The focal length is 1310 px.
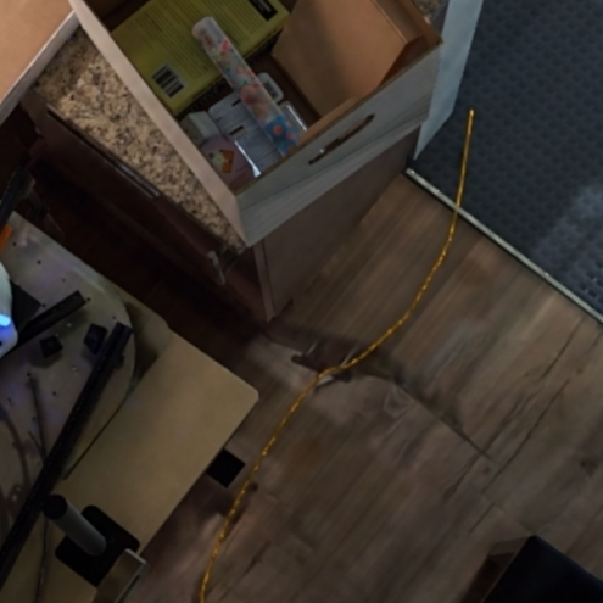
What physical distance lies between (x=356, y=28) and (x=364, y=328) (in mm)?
1033

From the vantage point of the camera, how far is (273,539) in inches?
100.02

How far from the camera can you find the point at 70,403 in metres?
1.64

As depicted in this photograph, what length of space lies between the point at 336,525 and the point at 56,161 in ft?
3.06

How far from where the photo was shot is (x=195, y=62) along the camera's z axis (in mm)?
1801

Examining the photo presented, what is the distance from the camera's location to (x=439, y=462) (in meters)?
2.57

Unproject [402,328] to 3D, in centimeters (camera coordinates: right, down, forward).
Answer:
(20.3, 5.4, 262.5)

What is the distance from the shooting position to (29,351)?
5.421 feet

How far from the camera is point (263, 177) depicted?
154.4cm

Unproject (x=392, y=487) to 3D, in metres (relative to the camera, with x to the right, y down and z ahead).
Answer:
(0.180, 0.367, 2.558)

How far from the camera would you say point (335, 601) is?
8.247 feet

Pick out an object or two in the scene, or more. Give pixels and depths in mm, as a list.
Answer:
- flat brown parcel (349, 4): 1664 mm

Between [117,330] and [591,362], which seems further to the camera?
[591,362]

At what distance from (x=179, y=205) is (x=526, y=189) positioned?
42.59 inches

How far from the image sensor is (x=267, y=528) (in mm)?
2545

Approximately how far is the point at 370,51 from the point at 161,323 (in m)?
0.43
